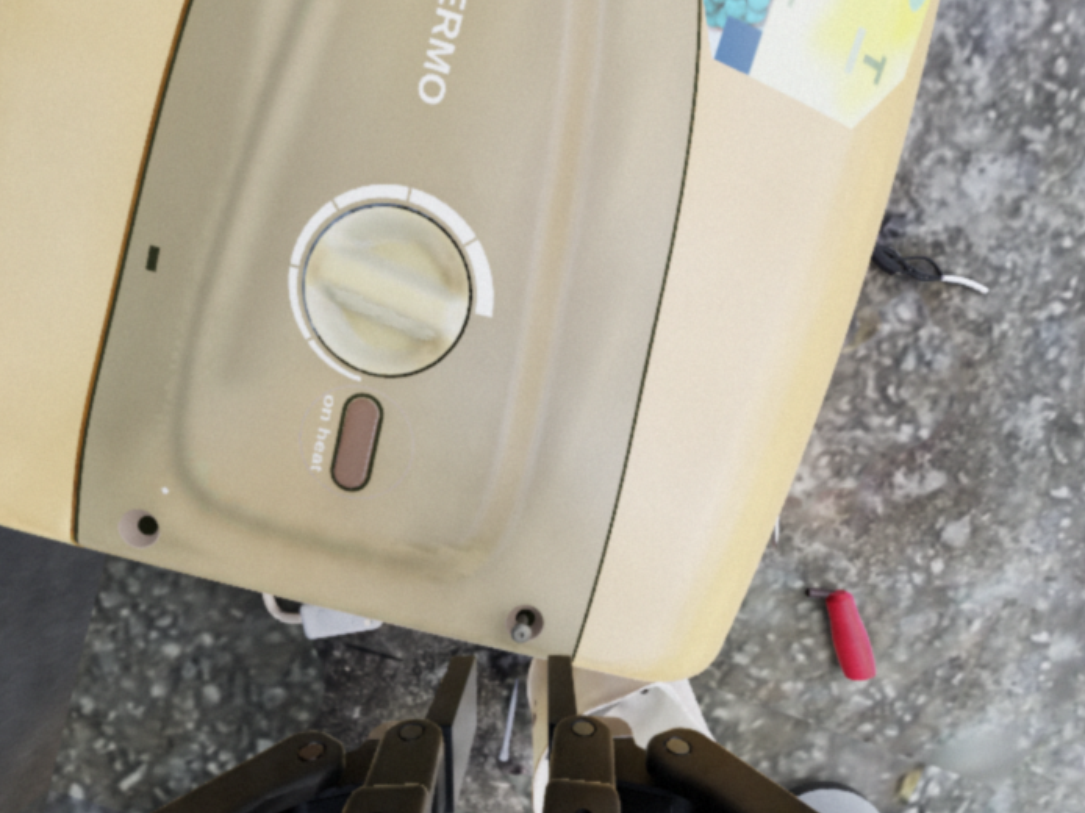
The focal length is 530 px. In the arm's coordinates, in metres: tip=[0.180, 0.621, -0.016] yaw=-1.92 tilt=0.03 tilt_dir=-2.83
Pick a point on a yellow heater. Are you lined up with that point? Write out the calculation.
Yellow heater: at (799, 238)
Going straight down, the gripper lands at: (518, 630)
Error right in the image: about 0.097 m
Error up in the image: about 0.142 m
Image right, in the arm's axes = (cos(yaw), sin(yaw)) = (cos(-1.92), sin(-1.92)) = (-0.342, -0.940)
Image up, in the arm's axes = (-sin(yaw), cos(yaw)) = (0.940, -0.342)
Move = error right * image right + error up * image up = 0.097 * (-0.342, -0.940) + 0.142 * (0.940, -0.342) = (0.100, -0.140) m
Target = tip + move = (0.180, 0.621) + (0.100, -0.140) = (0.280, 0.481) m
Distance to move = sqrt(0.100^2 + (-0.140)^2) = 0.172 m
Lined up (within 0.02 m)? 0.172 >= 0.02, so no
